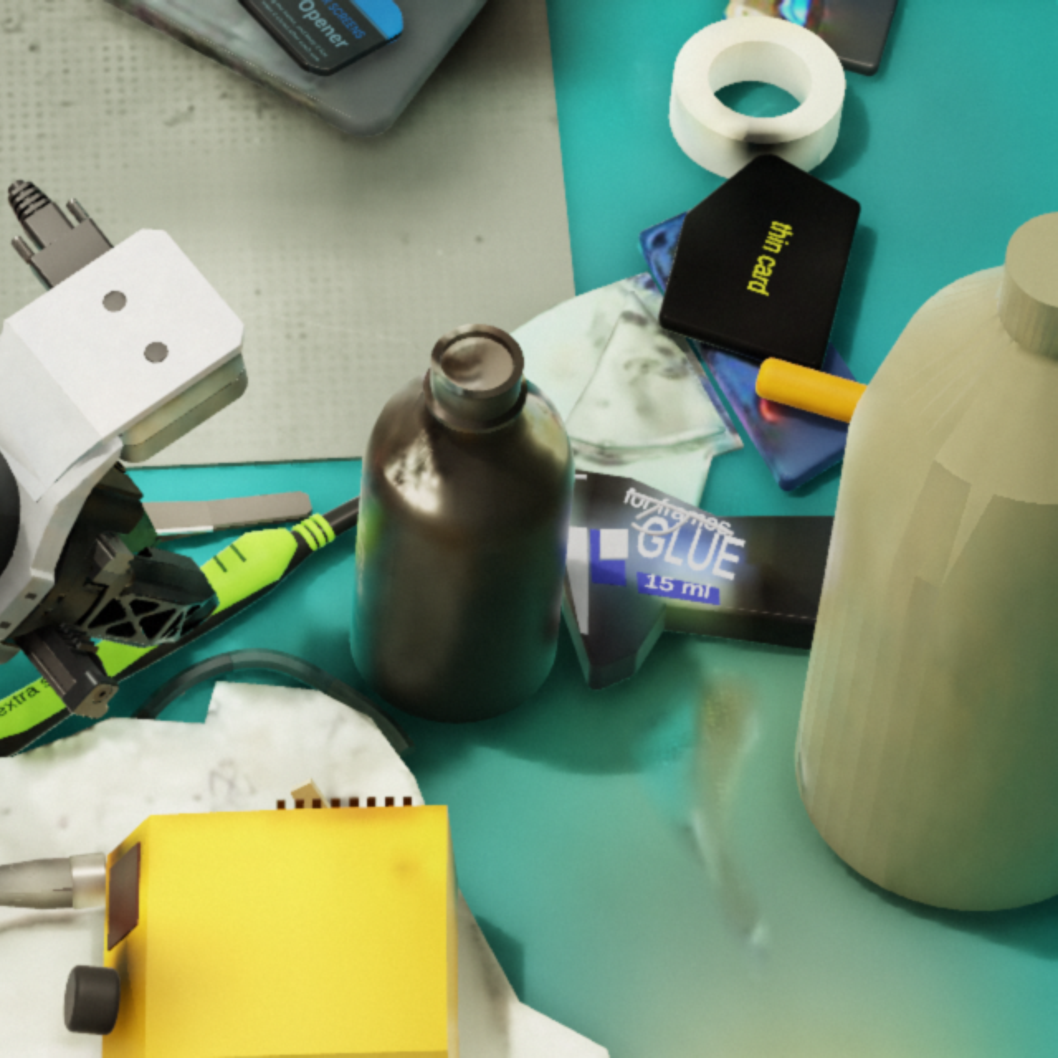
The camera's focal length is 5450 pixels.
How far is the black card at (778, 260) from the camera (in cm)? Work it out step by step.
Real size ≈ 5.1 cm
Opposite edges: (679, 234), (844, 278)
Apparent size = √((844 − 679)² + (278 − 234)²) = 171 px
Depth = focal length × real size ÷ apparent size = 5450 × 5.1 ÷ 171 = 162.5 cm
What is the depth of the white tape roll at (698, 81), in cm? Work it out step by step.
Real size ≈ 5.2 cm
Opposite edges: (671, 97), (842, 97)
Apparent size = 842 − 671 = 171 px
Depth = focal length × real size ÷ apparent size = 5450 × 5.2 ÷ 171 = 165.7 cm
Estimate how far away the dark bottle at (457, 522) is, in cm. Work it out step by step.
Real size ≈ 5.7 cm
Opposite edges: (358, 515), (568, 531)
Apparent size = √((568 − 358)² + (531 − 515)²) = 211 px
Depth = focal length × real size ÷ apparent size = 5450 × 5.7 ÷ 211 = 147.2 cm
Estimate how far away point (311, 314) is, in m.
1.617
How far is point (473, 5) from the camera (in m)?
1.677
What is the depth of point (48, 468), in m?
1.416
